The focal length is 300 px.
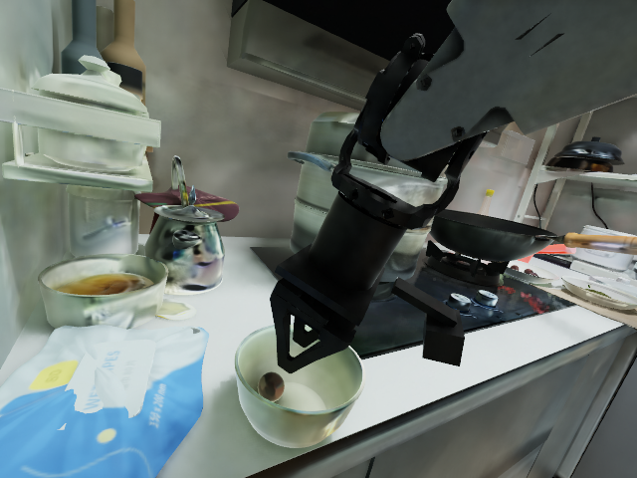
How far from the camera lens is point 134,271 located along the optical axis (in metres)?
0.44

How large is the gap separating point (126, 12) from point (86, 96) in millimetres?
318

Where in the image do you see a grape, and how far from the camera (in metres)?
(272, 389), 0.275 metres

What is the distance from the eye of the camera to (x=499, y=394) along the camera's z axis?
43.1 cm

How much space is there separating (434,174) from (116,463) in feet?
0.90

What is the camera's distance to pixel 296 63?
0.59m

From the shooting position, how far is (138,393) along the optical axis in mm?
241

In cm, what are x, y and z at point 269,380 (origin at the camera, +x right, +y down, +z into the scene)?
(-4.7, 13.4, 27.9)

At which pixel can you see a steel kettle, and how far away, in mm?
(193, 245), 434 mm

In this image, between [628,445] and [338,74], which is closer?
[338,74]

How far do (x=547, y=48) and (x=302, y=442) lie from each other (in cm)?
27.9

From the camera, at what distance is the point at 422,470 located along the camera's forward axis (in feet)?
1.45

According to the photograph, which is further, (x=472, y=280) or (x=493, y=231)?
(x=472, y=280)

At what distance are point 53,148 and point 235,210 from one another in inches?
11.29

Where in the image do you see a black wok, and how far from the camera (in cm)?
(469, 236), 70.1 cm

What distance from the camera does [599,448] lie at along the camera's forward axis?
97.6cm

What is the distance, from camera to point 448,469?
0.49 metres

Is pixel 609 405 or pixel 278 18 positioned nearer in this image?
pixel 278 18

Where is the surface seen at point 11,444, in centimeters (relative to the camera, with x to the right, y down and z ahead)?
(-19.6, 13.1, 18.9)

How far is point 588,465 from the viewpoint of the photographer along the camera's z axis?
3.275ft
